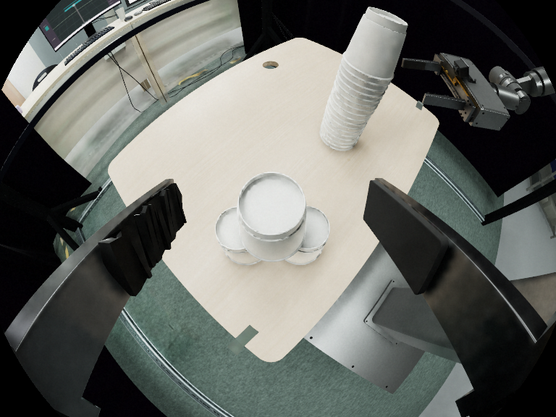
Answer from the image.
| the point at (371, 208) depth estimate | 8.0 centimetres |
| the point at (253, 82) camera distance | 49.0 centimetres |
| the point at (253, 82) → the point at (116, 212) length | 127.7 centimetres |
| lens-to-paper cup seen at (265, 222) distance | 17.8 centimetres |
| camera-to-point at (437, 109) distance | 121.0 centimetres |
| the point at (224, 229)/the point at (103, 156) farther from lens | the point at (103, 156) |
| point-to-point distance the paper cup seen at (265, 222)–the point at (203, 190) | 24.9 centimetres |
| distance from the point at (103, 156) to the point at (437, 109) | 280.9 centimetres |
